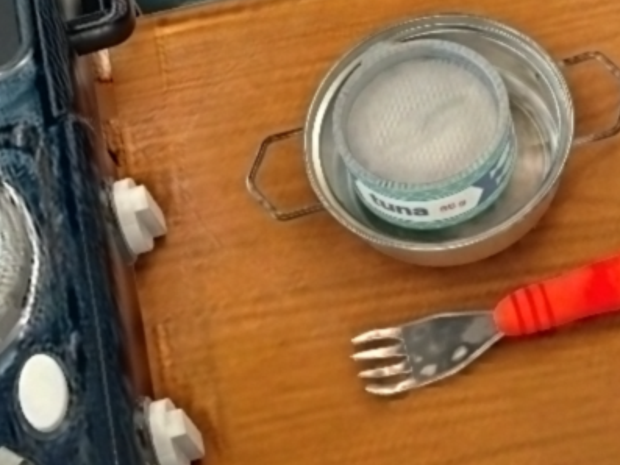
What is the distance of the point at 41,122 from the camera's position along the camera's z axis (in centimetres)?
72.3

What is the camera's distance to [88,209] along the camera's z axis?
703 millimetres

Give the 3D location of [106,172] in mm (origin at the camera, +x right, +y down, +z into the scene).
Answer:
(-77, -23, 733)

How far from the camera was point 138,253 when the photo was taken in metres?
0.725

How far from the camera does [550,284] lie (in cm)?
67.9

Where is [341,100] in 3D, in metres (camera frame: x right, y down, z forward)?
(0.012, -0.049, 0.711)

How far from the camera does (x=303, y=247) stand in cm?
72.4

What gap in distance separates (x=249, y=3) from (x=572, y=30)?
0.440ft

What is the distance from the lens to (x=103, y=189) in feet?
2.343

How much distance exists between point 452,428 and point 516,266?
2.65 inches

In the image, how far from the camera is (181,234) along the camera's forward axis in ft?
2.421

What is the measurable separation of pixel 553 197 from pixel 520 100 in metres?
0.044

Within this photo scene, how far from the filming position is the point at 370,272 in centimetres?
71.3

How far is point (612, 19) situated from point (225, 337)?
19.6 cm
